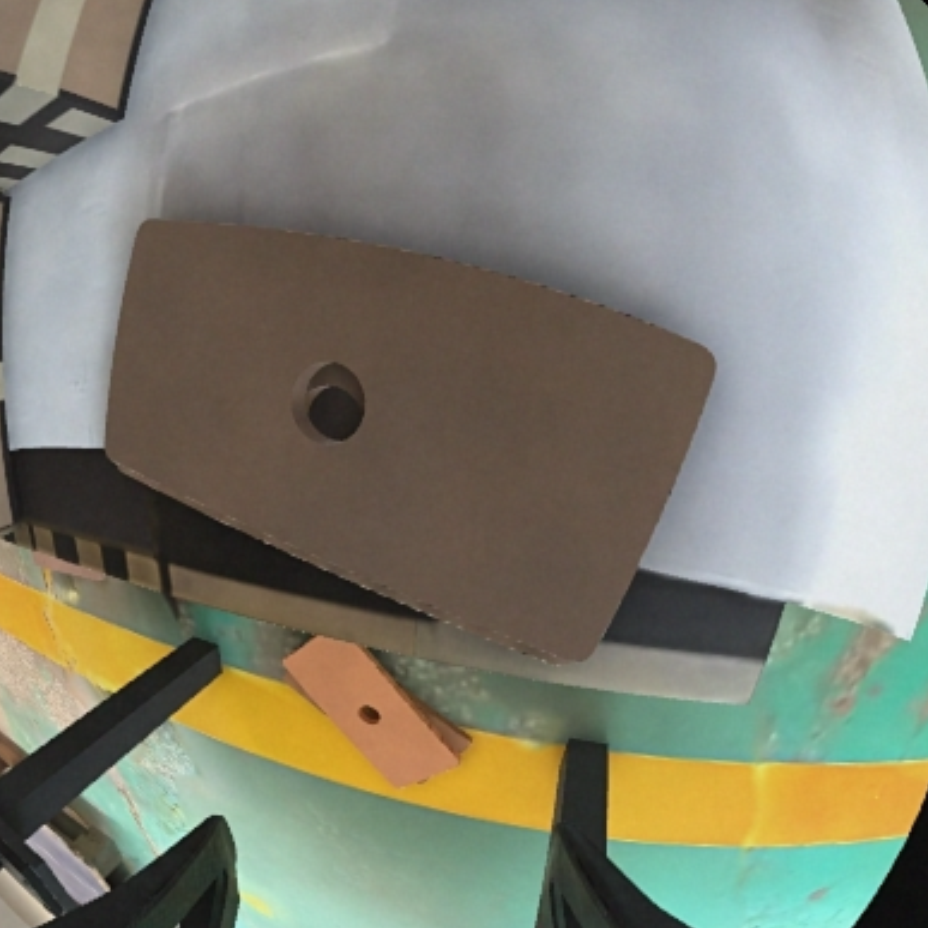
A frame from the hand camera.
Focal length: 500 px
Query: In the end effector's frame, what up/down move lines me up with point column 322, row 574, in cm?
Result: up 2.0 centimeters
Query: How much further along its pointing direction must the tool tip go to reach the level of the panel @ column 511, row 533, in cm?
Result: 6.7 centimeters
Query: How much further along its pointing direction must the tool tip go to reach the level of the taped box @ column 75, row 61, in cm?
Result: 10.4 centimeters
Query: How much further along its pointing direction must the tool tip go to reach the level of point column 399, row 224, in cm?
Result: 9.7 centimeters
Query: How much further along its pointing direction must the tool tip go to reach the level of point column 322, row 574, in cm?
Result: 11.0 centimeters
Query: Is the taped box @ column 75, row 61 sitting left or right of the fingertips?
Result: left
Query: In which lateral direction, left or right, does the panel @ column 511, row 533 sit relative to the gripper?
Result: right
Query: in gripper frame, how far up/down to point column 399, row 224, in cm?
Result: up 14.5 centimeters
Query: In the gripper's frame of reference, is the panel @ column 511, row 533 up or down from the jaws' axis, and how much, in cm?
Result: up 5.0 centimeters
